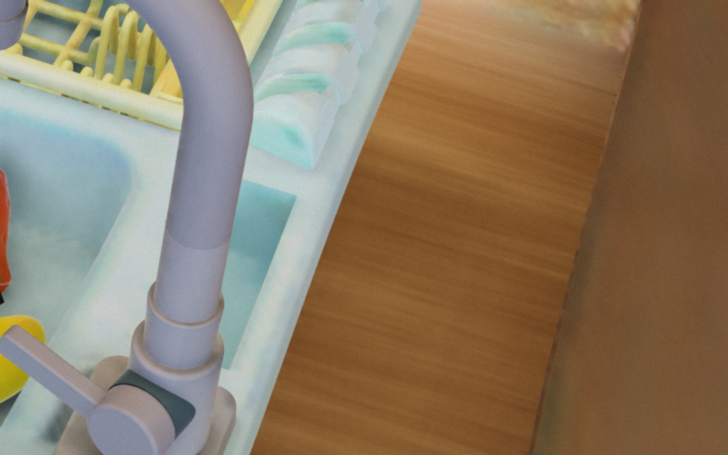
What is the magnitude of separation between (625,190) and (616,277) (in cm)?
4.9

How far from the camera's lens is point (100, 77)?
0.785 metres

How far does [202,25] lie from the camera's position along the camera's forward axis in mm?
495

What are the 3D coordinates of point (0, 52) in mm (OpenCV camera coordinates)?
(-137, -66, 724)

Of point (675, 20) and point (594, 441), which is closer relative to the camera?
point (594, 441)

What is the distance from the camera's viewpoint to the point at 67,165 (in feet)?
2.391

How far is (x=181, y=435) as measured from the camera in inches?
23.20

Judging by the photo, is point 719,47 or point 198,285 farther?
point 719,47

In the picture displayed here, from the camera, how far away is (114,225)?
680mm

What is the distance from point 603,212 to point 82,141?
197 millimetres

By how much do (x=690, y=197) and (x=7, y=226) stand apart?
258 millimetres

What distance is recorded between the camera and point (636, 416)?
0.644 metres

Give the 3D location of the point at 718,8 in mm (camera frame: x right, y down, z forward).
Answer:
(152, -94, 825)

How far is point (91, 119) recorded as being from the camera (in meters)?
0.719

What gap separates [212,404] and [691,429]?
0.166 m

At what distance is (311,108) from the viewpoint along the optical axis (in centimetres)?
72.0

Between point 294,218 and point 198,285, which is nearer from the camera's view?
point 198,285
